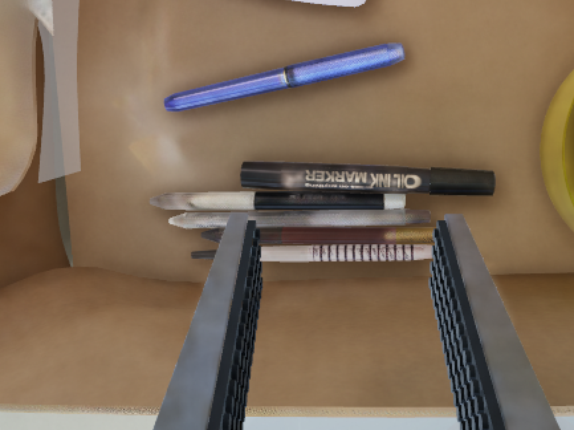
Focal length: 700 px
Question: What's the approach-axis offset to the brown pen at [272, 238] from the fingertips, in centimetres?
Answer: 17 cm

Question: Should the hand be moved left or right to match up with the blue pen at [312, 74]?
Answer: Left

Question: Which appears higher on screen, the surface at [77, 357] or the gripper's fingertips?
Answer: The gripper's fingertips

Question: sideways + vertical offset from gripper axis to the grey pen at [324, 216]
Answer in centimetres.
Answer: Left: 1 cm, down: 9 cm

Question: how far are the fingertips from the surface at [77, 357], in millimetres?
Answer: 126 mm

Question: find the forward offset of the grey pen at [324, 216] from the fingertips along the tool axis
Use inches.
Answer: 7 in

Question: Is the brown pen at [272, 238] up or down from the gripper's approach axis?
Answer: Down

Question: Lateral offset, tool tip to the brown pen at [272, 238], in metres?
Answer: Left: 0.03 m

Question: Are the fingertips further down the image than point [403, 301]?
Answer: No

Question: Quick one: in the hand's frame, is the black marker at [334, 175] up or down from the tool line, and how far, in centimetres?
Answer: Down: 7 cm

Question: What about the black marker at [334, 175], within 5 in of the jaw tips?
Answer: No

